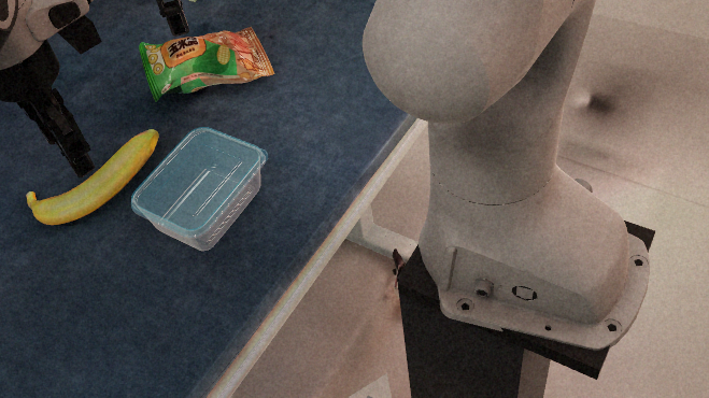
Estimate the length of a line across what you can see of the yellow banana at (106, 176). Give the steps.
True span ~ 16.2 cm
Edge pixels: (34, 215), (152, 153)
Span in pixels = sqrt((152 - 34)**2 + (215 - 153)**2) = 133 px
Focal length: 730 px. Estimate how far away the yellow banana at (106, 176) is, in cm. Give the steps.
Distance from the camera = focal length * true span / span in pixels = 730 * 16.2 / 133 = 88.9 cm
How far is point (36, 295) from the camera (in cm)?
84.0
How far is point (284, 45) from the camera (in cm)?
106.3
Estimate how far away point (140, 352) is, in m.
0.768
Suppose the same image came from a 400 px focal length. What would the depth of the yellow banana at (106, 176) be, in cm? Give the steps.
Distance from the camera = focal length * true span / span in pixels = 400 * 16.2 / 133 = 48.7 cm
